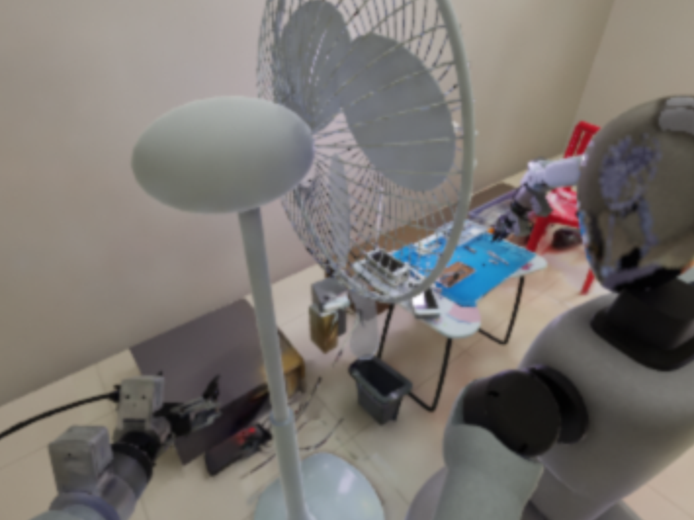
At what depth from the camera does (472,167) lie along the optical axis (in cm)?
31.2

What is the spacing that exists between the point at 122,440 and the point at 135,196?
1.111m

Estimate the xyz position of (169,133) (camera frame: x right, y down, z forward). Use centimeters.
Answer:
(-16.6, -11.8, 36.0)

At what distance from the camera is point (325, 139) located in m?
1.777

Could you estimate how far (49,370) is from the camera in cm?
144.2

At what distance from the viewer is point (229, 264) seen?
1.749m

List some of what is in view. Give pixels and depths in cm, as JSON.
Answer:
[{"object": "dark grey bin", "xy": [384, 386], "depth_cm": 131.6}, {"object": "floor fan", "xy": [335, 499], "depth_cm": 107.9}, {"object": "blue silicone mat", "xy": [483, 276], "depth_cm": 130.7}]

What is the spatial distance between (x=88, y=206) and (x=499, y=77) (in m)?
2.356

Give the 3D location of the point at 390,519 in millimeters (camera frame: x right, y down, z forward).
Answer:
(121, 733, 1089)

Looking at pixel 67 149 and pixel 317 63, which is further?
pixel 67 149

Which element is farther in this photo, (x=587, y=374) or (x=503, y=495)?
(x=587, y=374)

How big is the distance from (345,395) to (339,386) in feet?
0.160

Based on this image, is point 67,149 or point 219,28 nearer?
point 67,149

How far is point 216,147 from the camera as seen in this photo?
0.364 meters

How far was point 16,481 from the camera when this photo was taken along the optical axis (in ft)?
3.849

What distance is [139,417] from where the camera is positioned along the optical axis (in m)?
0.469

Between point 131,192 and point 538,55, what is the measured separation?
2656 millimetres

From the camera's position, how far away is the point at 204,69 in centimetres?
131.7
